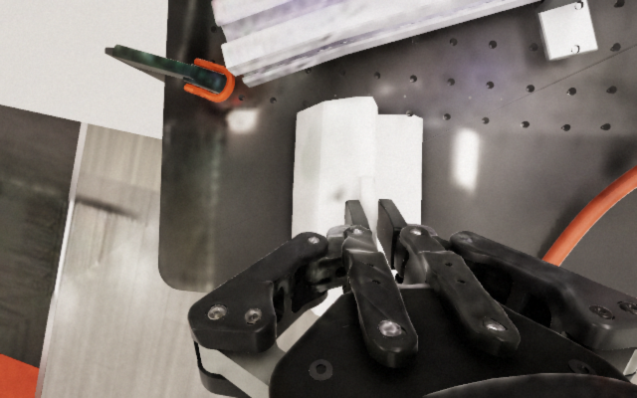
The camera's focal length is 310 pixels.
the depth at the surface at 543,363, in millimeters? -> Estimated at 72 millimeters.
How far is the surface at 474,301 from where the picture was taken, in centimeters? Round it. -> 8 centimeters.
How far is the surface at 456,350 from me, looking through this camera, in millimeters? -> I'd say 75 millimeters.
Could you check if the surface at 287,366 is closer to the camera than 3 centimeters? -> nope
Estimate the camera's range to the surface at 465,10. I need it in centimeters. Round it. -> Close to 20 centimeters.
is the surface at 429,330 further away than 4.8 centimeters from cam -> yep
